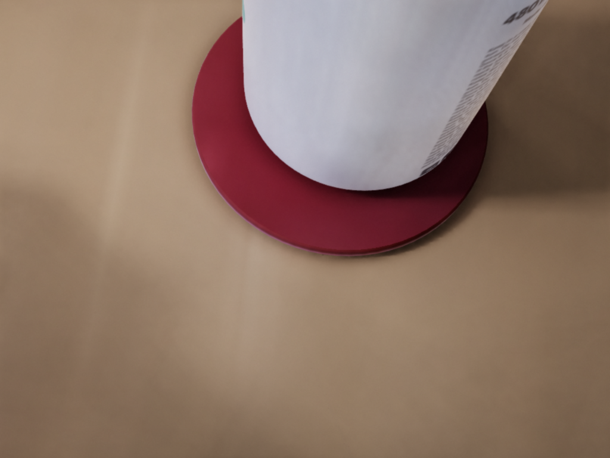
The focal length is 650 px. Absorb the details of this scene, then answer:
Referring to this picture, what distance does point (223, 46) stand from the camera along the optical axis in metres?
0.205

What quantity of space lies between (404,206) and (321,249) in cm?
2.8

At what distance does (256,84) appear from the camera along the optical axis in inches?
6.53

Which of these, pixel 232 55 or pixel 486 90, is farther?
pixel 232 55

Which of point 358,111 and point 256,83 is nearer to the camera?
point 358,111

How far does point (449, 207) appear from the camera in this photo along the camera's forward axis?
0.631ft

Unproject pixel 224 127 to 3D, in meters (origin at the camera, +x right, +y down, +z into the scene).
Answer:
(-0.024, -0.030, 0.195)

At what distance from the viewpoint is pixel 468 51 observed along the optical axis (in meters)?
0.125

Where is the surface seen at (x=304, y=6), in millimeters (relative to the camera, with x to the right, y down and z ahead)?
(0, -41, 122)

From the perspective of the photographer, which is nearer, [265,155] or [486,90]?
[486,90]

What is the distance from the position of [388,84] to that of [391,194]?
63mm

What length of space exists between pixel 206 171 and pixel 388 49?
3.31 inches

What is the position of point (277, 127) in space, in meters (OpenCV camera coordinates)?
(-0.007, -0.026, 0.171)

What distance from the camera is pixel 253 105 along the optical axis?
17.9cm

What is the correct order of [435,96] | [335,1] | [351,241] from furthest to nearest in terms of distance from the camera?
[351,241] > [435,96] > [335,1]

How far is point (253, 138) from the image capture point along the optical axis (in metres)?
0.195

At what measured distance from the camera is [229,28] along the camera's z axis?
20.7cm

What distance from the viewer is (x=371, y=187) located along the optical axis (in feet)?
0.600

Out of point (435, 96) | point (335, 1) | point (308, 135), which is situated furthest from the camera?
point (308, 135)

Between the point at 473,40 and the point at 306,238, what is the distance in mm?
81

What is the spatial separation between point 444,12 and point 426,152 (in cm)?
6.0

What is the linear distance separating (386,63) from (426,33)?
1.2 cm

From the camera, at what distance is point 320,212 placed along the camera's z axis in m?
0.189
